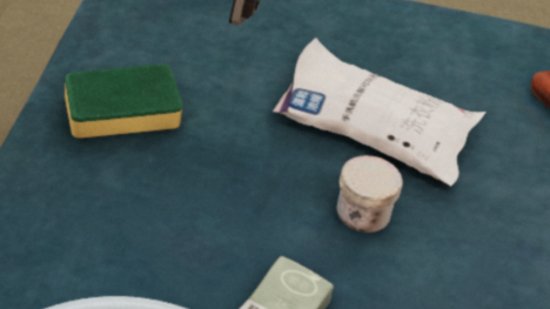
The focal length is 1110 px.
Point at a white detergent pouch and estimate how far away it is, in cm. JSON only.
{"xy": [369, 121], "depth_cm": 108.2}
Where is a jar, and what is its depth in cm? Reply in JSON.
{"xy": [374, 217], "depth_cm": 99.7}
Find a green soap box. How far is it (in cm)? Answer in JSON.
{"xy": [286, 299], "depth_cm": 91.9}
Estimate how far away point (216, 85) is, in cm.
116.1
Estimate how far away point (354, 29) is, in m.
1.243
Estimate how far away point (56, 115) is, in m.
1.115
